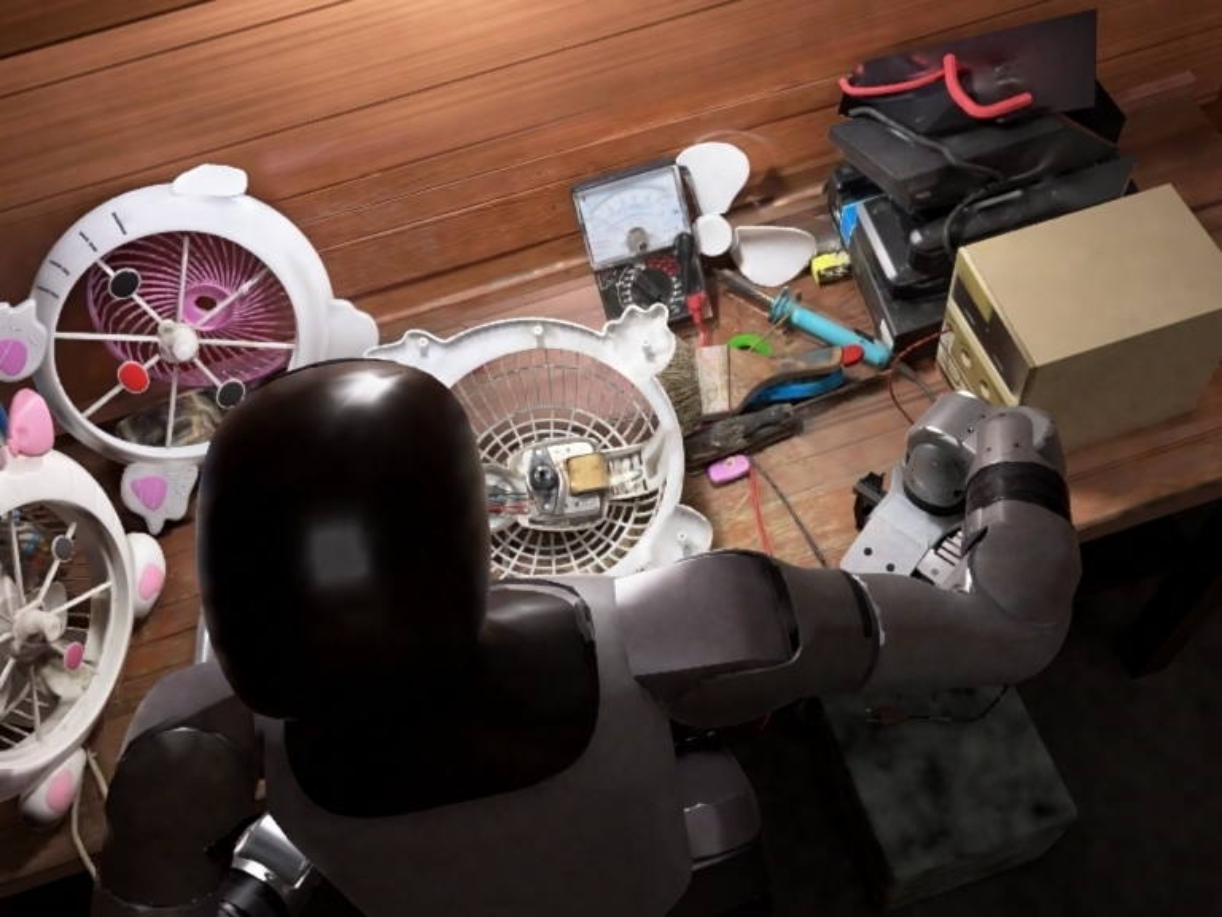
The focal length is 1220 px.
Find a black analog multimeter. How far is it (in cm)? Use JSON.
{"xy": [613, 222], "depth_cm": 112.2}
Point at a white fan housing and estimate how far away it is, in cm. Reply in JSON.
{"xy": [548, 467], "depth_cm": 103.8}
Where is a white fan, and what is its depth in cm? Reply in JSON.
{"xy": [61, 666], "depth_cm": 103.1}
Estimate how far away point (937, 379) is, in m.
1.130
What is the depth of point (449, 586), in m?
0.436
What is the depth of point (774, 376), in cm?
110.0
